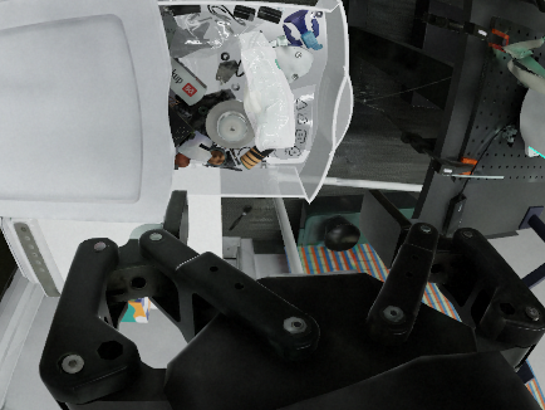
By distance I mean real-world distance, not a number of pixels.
Query: How distant is point (128,32) from point (383,43)? Tell me briefly.
Result: The estimated distance from point (128,32) to point (383,43) is 815mm.
Query: what is distance of point (342,257) to the camera
Tell me briefly.
Result: Looking through the camera, point (342,257) is about 1387mm away.
Query: Compare point (383,43) with point (204,317): which one is closer to the camera? Tell me briefly.
Result: Depth-wise, of point (383,43) and point (204,317), the nearer is point (204,317).
Query: How much more depth does point (234,211) have than point (176,276)? Tell me briefly.
Result: Measured from the camera, point (234,211) sits behind point (176,276) by 1375mm.
Query: Which is the more distant of point (128,32) and point (445,135)? Answer in a sentence.
Result: Between point (128,32) and point (445,135), the object deeper in the scene is point (445,135).
Query: distance point (342,257) and point (176,276)
Tell me briefly.
Result: Taking depth into account, point (342,257) and point (176,276) are 1349mm apart.
Query: Point (445,135) to point (234,211), how far? Tell me briefly.
Result: From point (445,135) to point (234,211) it is 1064mm.
